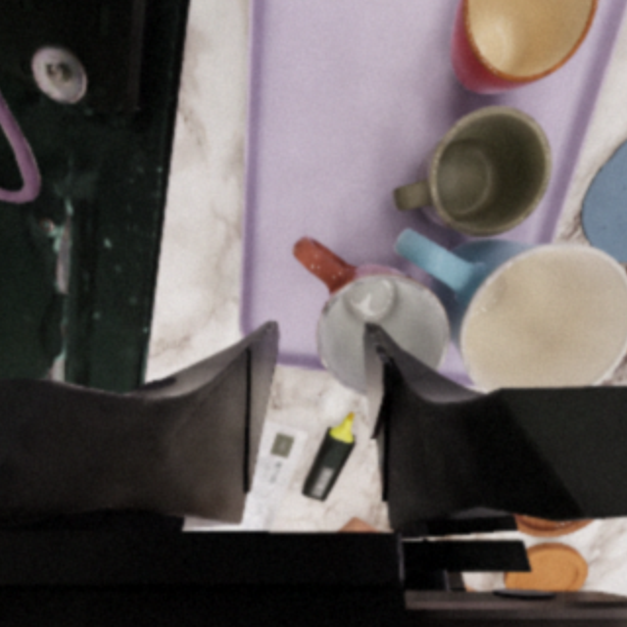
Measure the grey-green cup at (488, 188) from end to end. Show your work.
Real size ≈ 6.8 cm
Endpoints: (439, 139), (523, 223)
Size in the image = sqrt((523 - 439)^2 + (223 - 139)^2) = 119 px
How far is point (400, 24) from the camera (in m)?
0.193
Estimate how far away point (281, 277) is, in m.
0.238
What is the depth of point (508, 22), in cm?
18.7
